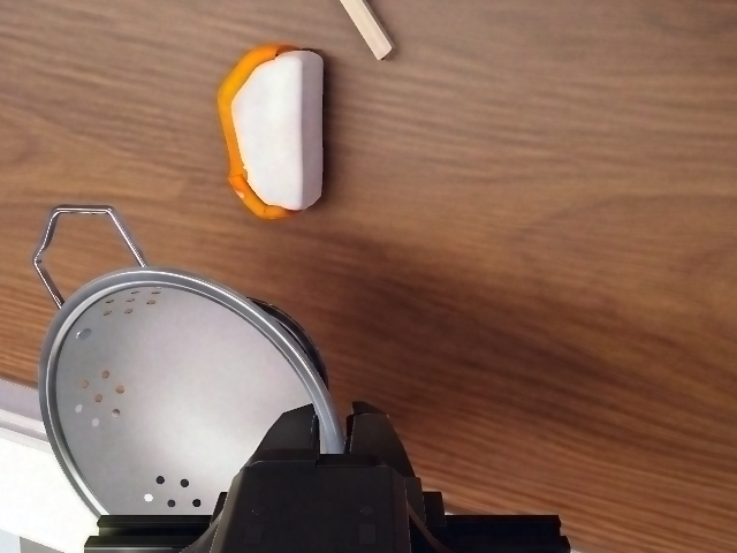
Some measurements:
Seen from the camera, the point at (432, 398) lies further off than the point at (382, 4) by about 37 mm.
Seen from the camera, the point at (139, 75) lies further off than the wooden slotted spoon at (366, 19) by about 37 mm.
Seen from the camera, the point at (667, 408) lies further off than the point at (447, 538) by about 95 mm.
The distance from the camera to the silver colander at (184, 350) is 209 mm.
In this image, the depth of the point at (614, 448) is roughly 243 mm.
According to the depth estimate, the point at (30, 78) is 272 mm from the camera.
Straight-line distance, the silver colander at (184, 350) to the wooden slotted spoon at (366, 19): 122 mm.
